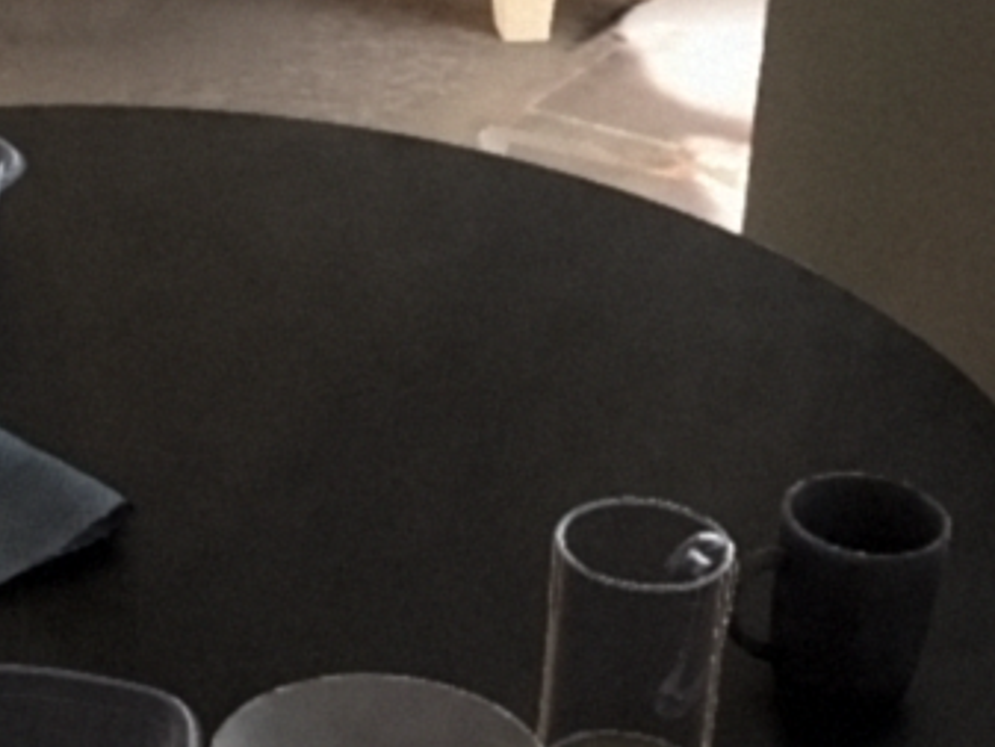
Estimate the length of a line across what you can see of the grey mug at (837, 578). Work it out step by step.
Actual size: about 12.6 cm
Opposite edges: (805, 708), (863, 475)
Size in the image = sqrt((863 - 805)^2 + (708 - 475)^2) = 240 px
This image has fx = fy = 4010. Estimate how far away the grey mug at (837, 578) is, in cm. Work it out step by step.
Distance from the camera = focal length * actual size / size in the image = 4010 * 12.6 / 240 = 210.5 cm
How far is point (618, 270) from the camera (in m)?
2.52
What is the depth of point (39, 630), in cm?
208.3
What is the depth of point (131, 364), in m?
2.35
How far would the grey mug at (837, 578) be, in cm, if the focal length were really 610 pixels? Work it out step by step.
Distance from the camera = focal length * actual size / size in the image = 610 * 12.6 / 240 = 32.0 cm
